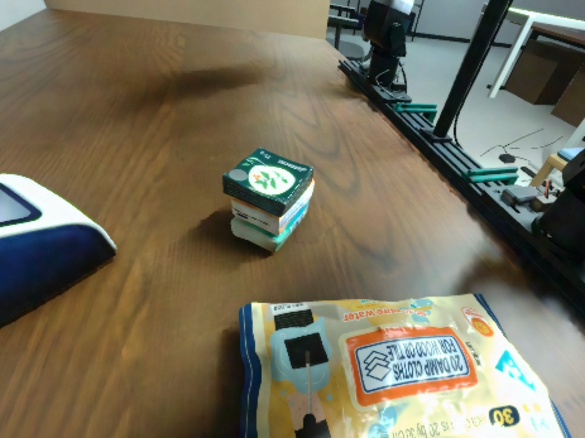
| camera proximity the spot at <215, 15> vs the teal green pack at <267, 241> | The teal green pack at <267, 241> |
| which farther the spot at <493, 30> vs the orange pack at <243, 210> | The spot at <493, 30> |
| measured depth of the dark green small box at <268, 191> | 257 mm |
| nearer of the spot at <511, 282> and the spot at <307, 22> | The spot at <511, 282> |
| the spot at <413, 226> vs the spot at <358, 177> farther | The spot at <358, 177> |
| depth reading for the spot at <24, 400> | 208 mm |
